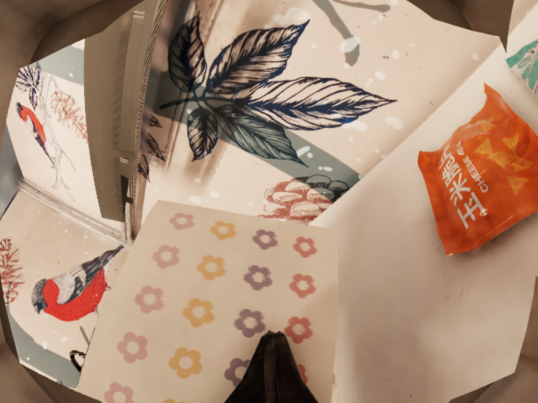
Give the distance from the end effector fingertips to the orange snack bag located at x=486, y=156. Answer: 211 mm.
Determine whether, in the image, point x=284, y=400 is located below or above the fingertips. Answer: Below.
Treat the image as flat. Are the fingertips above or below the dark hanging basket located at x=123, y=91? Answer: Below.
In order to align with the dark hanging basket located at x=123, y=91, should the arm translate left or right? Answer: Left.
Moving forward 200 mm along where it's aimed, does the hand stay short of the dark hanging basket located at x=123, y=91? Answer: Yes.
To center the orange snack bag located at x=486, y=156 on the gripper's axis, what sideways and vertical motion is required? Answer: 177 mm to the right, 68 mm up.
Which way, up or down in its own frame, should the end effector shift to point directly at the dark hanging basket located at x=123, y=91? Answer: Up.
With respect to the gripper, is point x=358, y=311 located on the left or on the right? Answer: Right.
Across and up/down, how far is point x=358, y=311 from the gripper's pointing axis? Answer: 109 mm to the right, 138 mm down.
